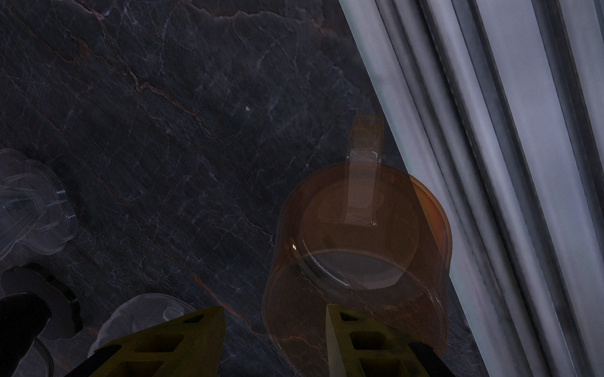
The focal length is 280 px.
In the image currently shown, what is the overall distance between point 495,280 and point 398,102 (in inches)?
5.90

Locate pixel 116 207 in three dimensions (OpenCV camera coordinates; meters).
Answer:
(-0.156, 0.016, 0.239)

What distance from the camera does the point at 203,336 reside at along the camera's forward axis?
0.088 m

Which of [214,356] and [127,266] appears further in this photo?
[127,266]

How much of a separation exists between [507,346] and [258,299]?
0.194 m

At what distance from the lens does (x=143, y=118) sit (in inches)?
8.02

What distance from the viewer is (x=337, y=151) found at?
177mm

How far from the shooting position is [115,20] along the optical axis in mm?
184

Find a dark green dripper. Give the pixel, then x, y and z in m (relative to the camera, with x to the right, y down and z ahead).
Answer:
(27, 312), at (-0.257, 0.116, 0.267)

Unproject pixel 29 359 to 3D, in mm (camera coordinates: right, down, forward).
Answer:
(-351, 221, 367)

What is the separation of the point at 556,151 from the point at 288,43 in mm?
157

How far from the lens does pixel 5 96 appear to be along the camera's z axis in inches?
8.98

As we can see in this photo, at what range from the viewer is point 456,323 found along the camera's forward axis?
197 millimetres

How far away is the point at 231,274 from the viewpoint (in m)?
0.233

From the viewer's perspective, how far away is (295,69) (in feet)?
0.548

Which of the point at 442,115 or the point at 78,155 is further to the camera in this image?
the point at 78,155

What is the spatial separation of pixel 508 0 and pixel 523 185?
99mm

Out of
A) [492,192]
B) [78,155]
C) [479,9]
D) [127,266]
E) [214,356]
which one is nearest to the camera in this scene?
[214,356]
